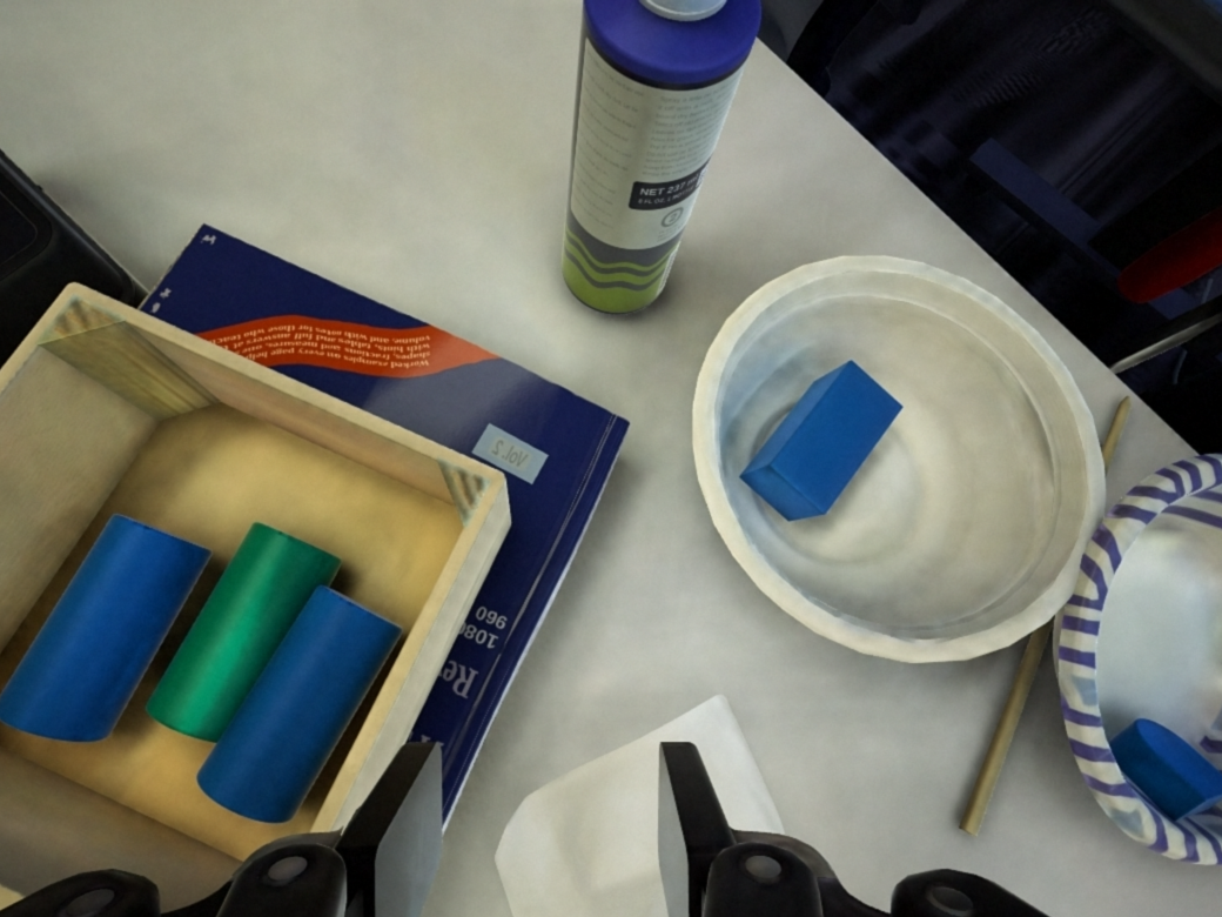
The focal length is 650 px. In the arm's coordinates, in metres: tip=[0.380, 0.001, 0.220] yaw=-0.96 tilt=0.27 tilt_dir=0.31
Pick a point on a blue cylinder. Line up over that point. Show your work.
Blue cylinder: pixel (322, 661)
Going straight down, the gripper lands at: (540, 712)
Error right in the image ≈ -0.063 m
Error up in the image ≈ 0.021 m
Image right, in the arm's axes = (cos(yaw), sin(yaw)) = (cos(-0.96), sin(-0.96)) = (0.574, -0.819)
Image up, in the arm's axes = (-sin(yaw), cos(yaw)) = (0.819, 0.574)
Move = error right × image right + error up × image up = -0.063 × (0.574, -0.819) + 0.021 × (0.819, 0.574) = (-0.019, 0.064) m
New position = tip + move = (0.380, 0.001) + (-0.019, 0.064) = (0.361, 0.065) m
Distance to move = √((-0.019)² + 0.064²) = 0.067 m
Lined up before moving (within 0.02 m)? 0.067 ≥ 0.02, so no
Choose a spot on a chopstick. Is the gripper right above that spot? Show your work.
Chopstick: pixel (971, 823)
Going straight down, the gripper lands at: (540, 712)
Error right in the image ≈ 0.169 m
Error up in the image ≈ -0.043 m
Image right, in the arm's axes = (cos(yaw), sin(yaw)) = (cos(-0.96), sin(-0.96)) = (0.574, -0.819)
Image up, in the arm's axes = (-sin(yaw), cos(yaw)) = (0.819, 0.574)
Move = error right × image right + error up × image up = 0.169 × (0.574, -0.819) + (-0.043) × (0.819, 0.574) = (0.062, -0.163) m
New position = tip + move = (0.380, 0.001) + (0.062, -0.163) = (0.442, -0.162) m
Distance to move = √(0.062² + (-0.163)²) = 0.174 m
Lined up (within 0.02 m)? 0.174 ≥ 0.02, so no
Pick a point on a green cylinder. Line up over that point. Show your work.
Green cylinder: pixel (237, 654)
Going straight down, the gripper lands at: (540, 712)
Error right in the image ≈ -0.088 m
Error up in the image ≈ 0.023 m
Image right, in the arm's axes = (cos(yaw), sin(yaw)) = (cos(-0.96), sin(-0.96)) = (0.574, -0.819)
Image up, in the arm's axes = (-sin(yaw), cos(yaw)) = (0.819, 0.574)
Move = error right × image right + error up × image up = -0.088 × (0.574, -0.819) + 0.023 × (0.819, 0.574) = (-0.032, 0.085) m
New position = tip + move = (0.380, 0.001) + (-0.032, 0.085) = (0.348, 0.086) m
Distance to move = √((-0.032)² + 0.085²) = 0.091 m
Lined up before moving (within 0.02 m)? 0.091 ≥ 0.02, so no
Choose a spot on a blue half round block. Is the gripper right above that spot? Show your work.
Blue half round block: pixel (1160, 756)
Going straight down, the gripper lands at: (540, 712)
Error right in the image ≈ 0.228 m
Error up in the image ≈ -0.014 m
Image right, in the arm's axes = (cos(yaw), sin(yaw)) = (cos(-0.96), sin(-0.96)) = (0.574, -0.819)
Image up, in the arm's axes = (-sin(yaw), cos(yaw)) = (0.819, 0.574)
Move = error right × image right + error up × image up = 0.228 × (0.574, -0.819) + (-0.014) × (0.819, 0.574) = (0.119, -0.195) m
New position = tip + move = (0.380, 0.001) + (0.119, -0.195) = (0.499, -0.194) m
Distance to move = √(0.119² + (-0.195)²) = 0.228 m
Lined up (within 0.02 m)? 0.228 ≥ 0.02, so no
